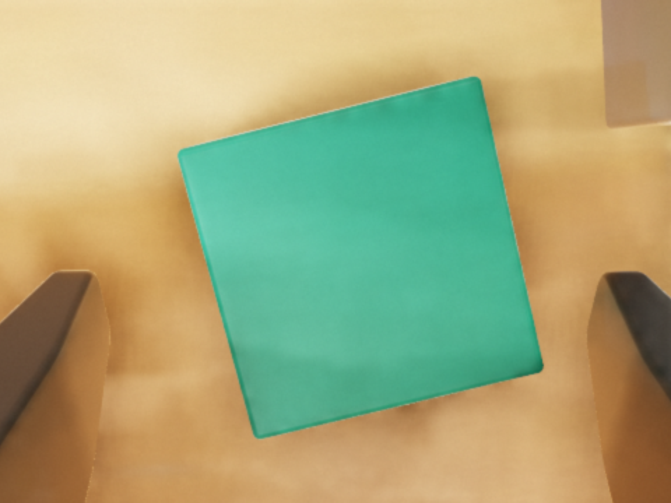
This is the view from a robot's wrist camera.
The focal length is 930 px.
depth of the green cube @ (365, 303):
8.9 cm
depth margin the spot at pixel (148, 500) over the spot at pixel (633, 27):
2.1 cm
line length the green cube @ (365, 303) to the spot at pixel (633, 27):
4.4 cm
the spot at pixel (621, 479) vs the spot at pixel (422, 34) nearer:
The spot at pixel (621, 479)
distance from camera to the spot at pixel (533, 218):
11.7 cm
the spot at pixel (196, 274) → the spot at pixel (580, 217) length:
4.9 cm
